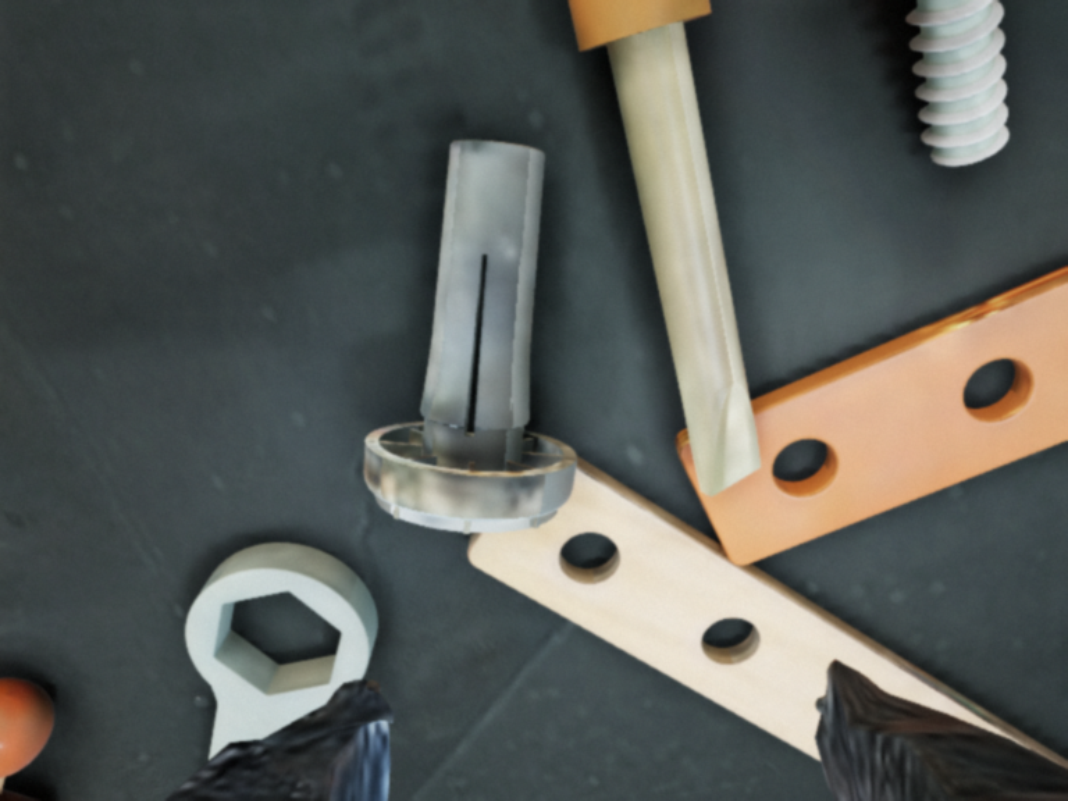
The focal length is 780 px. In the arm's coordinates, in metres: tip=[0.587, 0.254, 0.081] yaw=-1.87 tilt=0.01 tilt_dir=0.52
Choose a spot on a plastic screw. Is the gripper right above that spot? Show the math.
Plastic screw: pixel (961, 31)
Where the gripper would land: (576, 426)
Gap right in the image ≈ 0.052 m
Gap up in the image ≈ 0.068 m
Image right, in the arm's axes = (cos(yaw), sin(yaw)) = (cos(-1.87), sin(-1.87)) = (-0.295, -0.956)
Image up, in the arm's axes = (-sin(yaw), cos(yaw)) = (0.956, -0.295)
Move = gap right × image right + gap up × image up = 0.052 × (-0.295, -0.956) + 0.068 × (0.956, -0.295) = (0.050, -0.070) m
Goal = tip + move = (0.587, 0.254) + (0.050, -0.070) = (0.637, 0.184) m
Length of the move = √(0.050² + (-0.070)²) = 0.086 m
Lined up (within 0.02 m)? 0.086 ≥ 0.02, so no
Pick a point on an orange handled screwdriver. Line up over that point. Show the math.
Orange handled screwdriver: pixel (729, 417)
Where the gripper would land: (576, 426)
Gap right in the image ≈ 0.026 m
Gap up in the image ≈ 0.009 m
Image right, in the arm's axes = (cos(yaw), sin(yaw)) = (cos(-1.87), sin(-1.87)) = (-0.295, -0.956)
Image up, in the arm's axes = (-sin(yaw), cos(yaw)) = (0.956, -0.295)
Move = gap right × image right + gap up × image up = 0.026 × (-0.295, -0.956) + 0.009 × (0.956, -0.295) = (0.001, -0.028) m
Goal = tip + move = (0.587, 0.254) + (0.001, -0.028) = (0.588, 0.226) m
Length of the move = √(0.001² + (-0.028)²) = 0.028 m
Lined up before moving (within 0.02 m)? 0.028 ≥ 0.02, so no
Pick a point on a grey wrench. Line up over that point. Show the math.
Grey wrench: pixel (337, 593)
Where the gripper would land: (576, 426)
Gap right in the image ≈ -0.047 m
Gap up in the image ≈ -0.031 m
Image right, in the arm's axes = (cos(yaw), sin(yaw)) = (cos(-1.87), sin(-1.87)) = (-0.295, -0.956)
Image up, in the arm's axes = (-sin(yaw), cos(yaw)) = (0.956, -0.295)
Move = gap right × image right + gap up × image up = -0.047 × (-0.295, -0.956) + (-0.031) × (0.956, -0.295) = (-0.016, 0.054) m
Goal = tip + move = (0.587, 0.254) + (-0.016, 0.054) = (0.571, 0.308) m
Length of the move = √((-0.016)² + 0.054²) = 0.056 m
Lined up before moving (within 0.02 m)? 0.056 ≥ 0.02, so no
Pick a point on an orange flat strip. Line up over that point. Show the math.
Orange flat strip: pixel (908, 408)
Where the gripper would land: (576, 426)
Gap right in the image ≈ 0.061 m
Gap up in the image ≈ 0.007 m
Image right, in the arm's axes = (cos(yaw), sin(yaw)) = (cos(-1.87), sin(-1.87)) = (-0.295, -0.956)
Image up, in the arm's axes = (-sin(yaw), cos(yaw)) = (0.956, -0.295)
Move = gap right × image right + gap up × image up = 0.061 × (-0.295, -0.956) + 0.007 × (0.956, -0.295) = (-0.011, -0.060) m
Goal = tip + move = (0.587, 0.254) + (-0.011, -0.060) = (0.576, 0.194) m
Length of the move = √((-0.011)² + (-0.060)²) = 0.061 m
Lined up before moving (within 0.02 m)? 0.061 ≥ 0.02, so no
